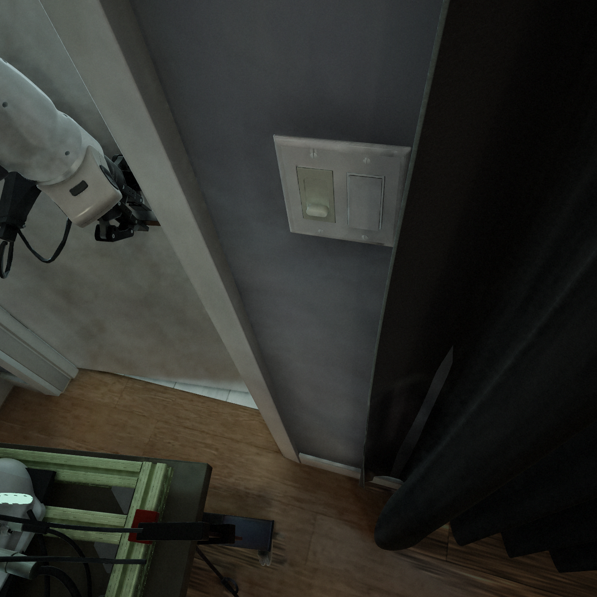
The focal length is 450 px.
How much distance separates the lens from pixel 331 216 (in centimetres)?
44.7

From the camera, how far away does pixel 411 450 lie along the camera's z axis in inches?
40.58

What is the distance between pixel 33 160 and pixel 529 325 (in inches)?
20.84

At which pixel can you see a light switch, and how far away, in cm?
[365, 218], 43.3 cm

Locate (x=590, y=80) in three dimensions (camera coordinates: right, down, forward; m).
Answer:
(0.180, -0.135, 0.280)

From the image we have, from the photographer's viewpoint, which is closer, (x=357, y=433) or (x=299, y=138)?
(x=299, y=138)

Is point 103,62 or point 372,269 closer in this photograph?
point 103,62

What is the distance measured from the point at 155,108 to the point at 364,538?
1271 millimetres

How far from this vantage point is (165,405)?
1558 mm

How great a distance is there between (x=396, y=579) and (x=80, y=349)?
3.838ft

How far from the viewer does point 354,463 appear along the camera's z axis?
4.182 feet

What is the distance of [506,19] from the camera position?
0.242 m

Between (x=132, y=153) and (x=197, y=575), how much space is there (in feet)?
4.115

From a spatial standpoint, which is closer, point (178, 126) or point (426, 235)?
point (426, 235)

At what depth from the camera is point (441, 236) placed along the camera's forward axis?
39.7 centimetres

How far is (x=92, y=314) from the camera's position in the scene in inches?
48.41

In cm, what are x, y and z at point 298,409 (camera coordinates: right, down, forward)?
(0.1, 24.6, 100.6)

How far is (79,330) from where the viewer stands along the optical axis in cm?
134.4
